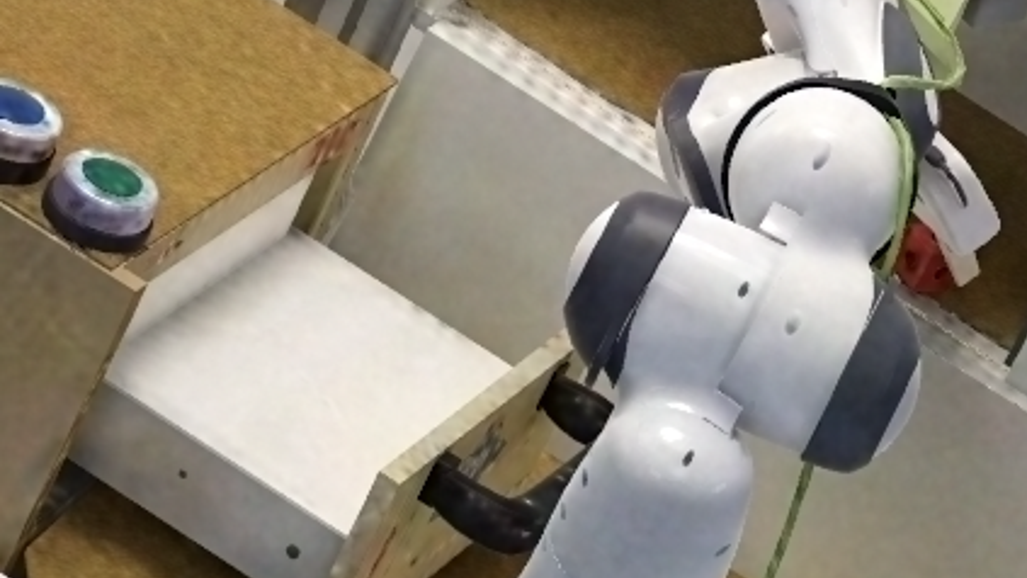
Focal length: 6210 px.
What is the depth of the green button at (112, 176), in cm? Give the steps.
Physical size: about 4.0 cm
Edges: (82, 167), (141, 186)
Apparent size = sqrt((141 - 82)^2 + (186 - 167)^2) = 62 px
Depth = focal length * physical size / apparent size = 6210 * 4.0 / 62 = 400.6 cm
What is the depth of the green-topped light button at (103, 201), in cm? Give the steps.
Physical size: about 7.3 cm
Edges: (48, 180), (152, 221)
Apparent size = sqrt((152 - 48)^2 + (221 - 180)^2) = 112 px
Depth = focal length * physical size / apparent size = 6210 * 7.3 / 112 = 404.8 cm
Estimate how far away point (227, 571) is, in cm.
412.5
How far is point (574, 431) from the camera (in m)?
4.20
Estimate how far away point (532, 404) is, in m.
4.20
